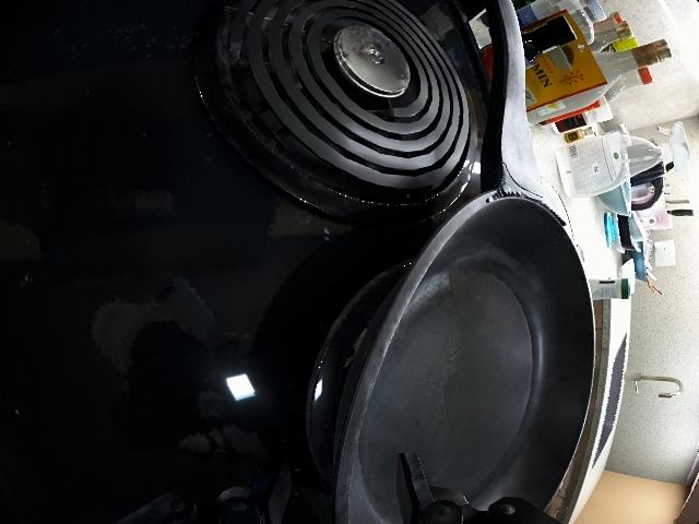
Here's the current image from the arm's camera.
the clear spray bottle at (615,158) depth value	36.4 centimetres.
est. distance the frosted glass bottle at (609,60) to the clear spray bottle at (615,158)	20.2 centimetres.
the frosted glass bottle at (609,60) depth value	22.9 centimetres.
lens-to-surface at (463,321) distance	18.6 centimetres.
the surface at (223,167) compared to the surface at (498,366), nearer	The surface at (223,167).
the surface at (234,51) distance to camera	12.2 centimetres.
